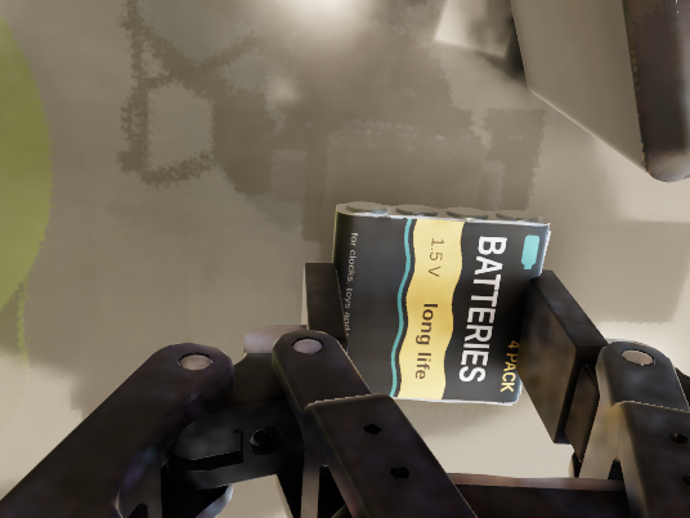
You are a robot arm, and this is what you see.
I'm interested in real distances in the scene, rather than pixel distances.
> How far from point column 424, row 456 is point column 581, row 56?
~8.0 cm.
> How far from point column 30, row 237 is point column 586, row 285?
~14.8 cm.
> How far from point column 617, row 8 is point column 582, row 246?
~9.7 cm.
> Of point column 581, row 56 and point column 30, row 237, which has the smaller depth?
Point column 581, row 56.
